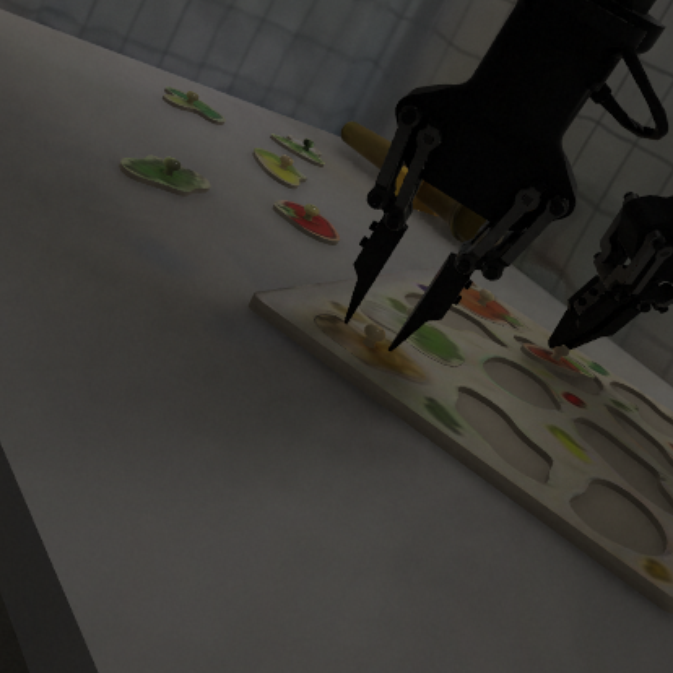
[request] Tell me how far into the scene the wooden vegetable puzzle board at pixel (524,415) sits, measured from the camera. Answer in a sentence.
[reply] In camera coordinates, the wooden vegetable puzzle board at pixel (524,415) has a depth of 50.7 cm.
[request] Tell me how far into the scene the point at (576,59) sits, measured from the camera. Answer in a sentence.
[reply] In camera coordinates, the point at (576,59) has a depth of 38.1 cm.
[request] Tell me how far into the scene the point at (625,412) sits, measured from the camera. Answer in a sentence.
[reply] In camera coordinates, the point at (625,412) has a depth of 61.0 cm.
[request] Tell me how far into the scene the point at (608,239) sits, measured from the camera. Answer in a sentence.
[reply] In camera coordinates, the point at (608,239) has a depth of 57.5 cm.
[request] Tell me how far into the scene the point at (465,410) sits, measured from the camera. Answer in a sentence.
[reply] In camera coordinates, the point at (465,410) has a depth of 48.1 cm.
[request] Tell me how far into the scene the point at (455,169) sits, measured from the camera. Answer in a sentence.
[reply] In camera coordinates, the point at (455,169) has a depth of 42.5 cm.
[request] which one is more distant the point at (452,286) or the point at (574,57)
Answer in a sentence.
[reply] Depth comparison of the point at (452,286) and the point at (574,57): the farther is the point at (452,286).
